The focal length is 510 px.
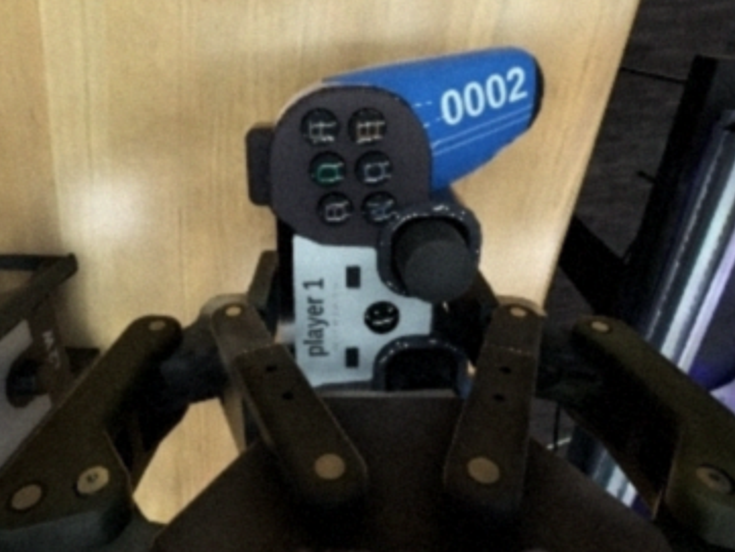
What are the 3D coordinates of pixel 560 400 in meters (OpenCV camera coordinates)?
(0.048, 0.030, 0.140)

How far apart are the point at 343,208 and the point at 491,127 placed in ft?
0.16

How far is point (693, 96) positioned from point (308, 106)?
12.67 inches

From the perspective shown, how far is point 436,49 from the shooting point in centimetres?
19.7

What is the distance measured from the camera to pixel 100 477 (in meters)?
0.09

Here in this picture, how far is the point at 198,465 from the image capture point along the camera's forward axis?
0.31 meters

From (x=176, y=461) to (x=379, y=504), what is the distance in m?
0.25

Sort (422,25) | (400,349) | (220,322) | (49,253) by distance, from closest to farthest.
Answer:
1. (220,322)
2. (400,349)
3. (422,25)
4. (49,253)

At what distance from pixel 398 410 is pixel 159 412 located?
63mm

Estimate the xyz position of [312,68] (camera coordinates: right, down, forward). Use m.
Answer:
(-0.023, -0.086, 0.197)

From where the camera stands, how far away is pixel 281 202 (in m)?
0.14

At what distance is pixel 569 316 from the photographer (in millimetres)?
1465

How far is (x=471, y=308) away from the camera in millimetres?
154

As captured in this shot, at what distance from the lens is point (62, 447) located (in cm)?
9.3

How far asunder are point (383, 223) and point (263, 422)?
0.07 meters

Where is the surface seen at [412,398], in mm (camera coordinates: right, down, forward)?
(9, 25, 113)

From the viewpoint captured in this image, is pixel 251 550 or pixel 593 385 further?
pixel 593 385

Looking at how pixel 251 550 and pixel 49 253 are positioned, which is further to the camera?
pixel 49 253

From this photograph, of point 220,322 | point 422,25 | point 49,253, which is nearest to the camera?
point 220,322

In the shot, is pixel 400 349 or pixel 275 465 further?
pixel 400 349

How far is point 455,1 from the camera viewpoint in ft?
0.62

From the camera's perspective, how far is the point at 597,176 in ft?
4.13
